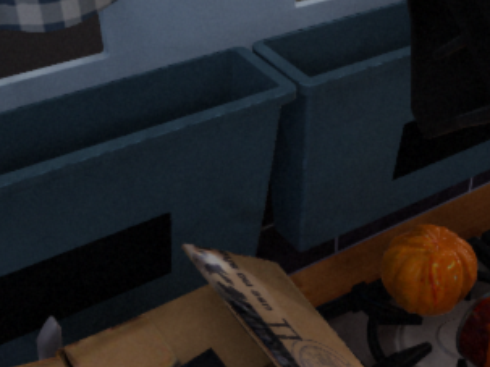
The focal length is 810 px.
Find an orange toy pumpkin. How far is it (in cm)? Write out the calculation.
Pixel: (434, 267)
Opposite edges: (396, 237), (460, 301)
Apparent size = √((460 − 396)² + (301 − 237)²) = 91 px
Real size ≈ 5.4 cm
Depth = focal length × real size ÷ apparent size = 810 × 5.4 ÷ 91 = 48.1 cm
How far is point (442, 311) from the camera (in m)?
0.475
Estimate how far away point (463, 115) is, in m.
0.246
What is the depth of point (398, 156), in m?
0.497
